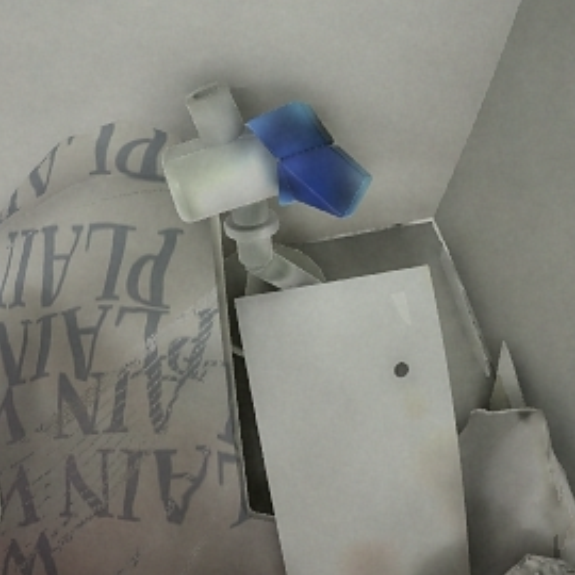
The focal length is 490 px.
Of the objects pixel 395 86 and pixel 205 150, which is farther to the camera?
pixel 395 86

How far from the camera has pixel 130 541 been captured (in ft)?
0.458

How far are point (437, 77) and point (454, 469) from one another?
131mm

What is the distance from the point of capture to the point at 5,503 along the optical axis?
0.132 meters

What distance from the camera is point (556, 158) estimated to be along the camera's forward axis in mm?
133

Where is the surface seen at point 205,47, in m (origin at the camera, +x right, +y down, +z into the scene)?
(-0.022, -0.066, 0.122)

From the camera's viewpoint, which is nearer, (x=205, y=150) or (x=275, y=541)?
(x=205, y=150)

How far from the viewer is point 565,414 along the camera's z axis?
15.1 centimetres

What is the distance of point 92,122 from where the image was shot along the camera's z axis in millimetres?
134

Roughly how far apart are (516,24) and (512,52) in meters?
0.010

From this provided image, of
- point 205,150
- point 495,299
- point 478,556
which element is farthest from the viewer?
point 495,299

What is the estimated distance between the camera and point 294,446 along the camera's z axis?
15.7cm

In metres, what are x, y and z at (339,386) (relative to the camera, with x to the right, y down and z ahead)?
(0.017, 0.033, 0.159)

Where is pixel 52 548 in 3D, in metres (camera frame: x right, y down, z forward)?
(-0.076, 0.086, 0.131)

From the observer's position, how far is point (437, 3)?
0.123 meters

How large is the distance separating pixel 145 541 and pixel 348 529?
0.221ft

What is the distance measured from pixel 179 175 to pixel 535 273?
12.4 centimetres

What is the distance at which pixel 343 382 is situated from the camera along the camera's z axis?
159 millimetres

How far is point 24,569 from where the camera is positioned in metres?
0.125

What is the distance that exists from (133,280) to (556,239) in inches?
5.55

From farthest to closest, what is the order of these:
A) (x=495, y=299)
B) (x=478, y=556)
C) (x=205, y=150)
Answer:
(x=495, y=299) → (x=478, y=556) → (x=205, y=150)

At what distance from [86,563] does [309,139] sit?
0.481 ft
